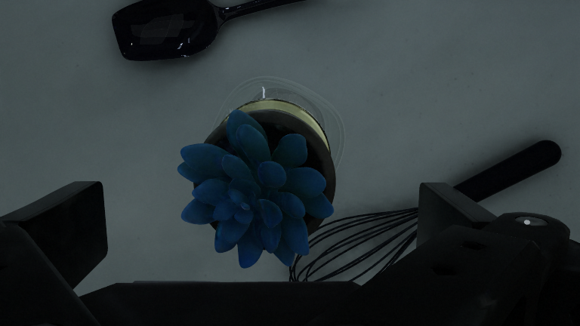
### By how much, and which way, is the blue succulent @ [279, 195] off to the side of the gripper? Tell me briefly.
Approximately 3 millimetres to the right.

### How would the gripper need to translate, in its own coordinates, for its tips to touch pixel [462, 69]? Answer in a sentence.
The move is 159 millimetres to the right, 43 millimetres up and 275 millimetres forward.

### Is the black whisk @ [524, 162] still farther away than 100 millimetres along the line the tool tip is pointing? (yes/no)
yes

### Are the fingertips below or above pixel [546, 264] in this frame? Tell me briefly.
The fingertips appear above pixel [546, 264] in the frame.

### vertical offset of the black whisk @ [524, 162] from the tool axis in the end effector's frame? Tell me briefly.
It's 35 millimetres down.

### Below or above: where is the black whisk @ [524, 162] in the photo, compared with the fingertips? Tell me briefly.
The black whisk @ [524, 162] appears above the fingertips in the photo.

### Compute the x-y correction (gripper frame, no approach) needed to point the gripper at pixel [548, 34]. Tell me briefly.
Roughly 231 millimetres to the right and 73 millimetres up.

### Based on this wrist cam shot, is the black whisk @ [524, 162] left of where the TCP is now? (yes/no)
no

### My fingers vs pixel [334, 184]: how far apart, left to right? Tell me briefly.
Should be 26 millimetres to the right.

